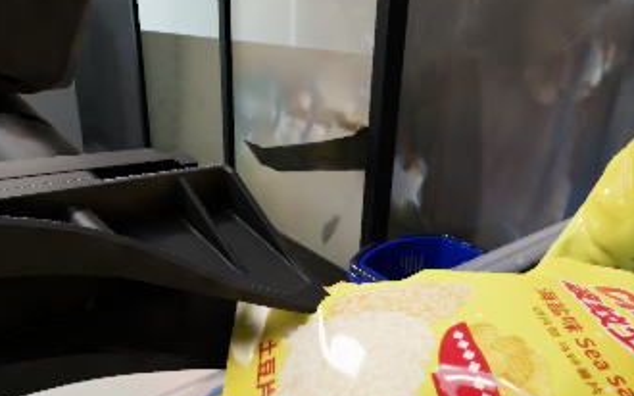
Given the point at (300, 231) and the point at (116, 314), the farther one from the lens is the point at (300, 231).
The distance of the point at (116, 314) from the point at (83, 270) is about 4.6 cm.
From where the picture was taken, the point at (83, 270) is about 17.0 cm away.
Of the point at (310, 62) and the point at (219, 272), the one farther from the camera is the point at (310, 62).
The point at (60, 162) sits 19.3 cm from the camera.
